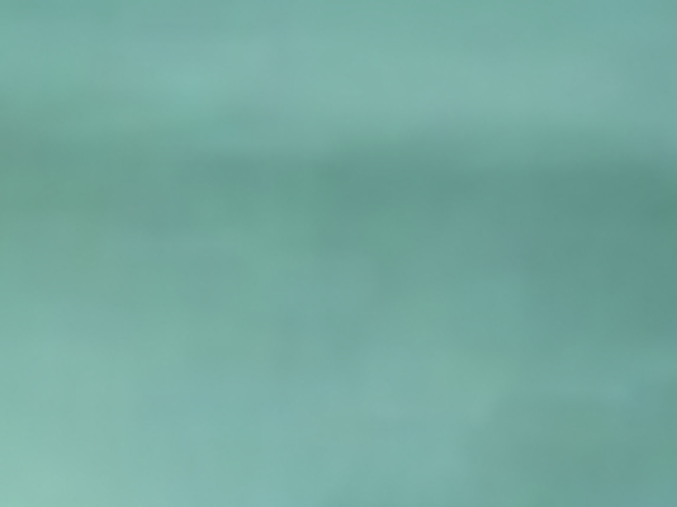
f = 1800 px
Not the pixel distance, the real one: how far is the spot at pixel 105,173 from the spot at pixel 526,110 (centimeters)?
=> about 2.9 cm
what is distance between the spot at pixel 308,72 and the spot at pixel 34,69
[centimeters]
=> about 1.9 cm
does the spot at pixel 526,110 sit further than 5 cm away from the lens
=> yes
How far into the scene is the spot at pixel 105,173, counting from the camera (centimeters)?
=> about 12.3 cm
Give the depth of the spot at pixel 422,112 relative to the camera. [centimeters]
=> about 12.0 cm
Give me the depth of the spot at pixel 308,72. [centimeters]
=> about 12.1 cm
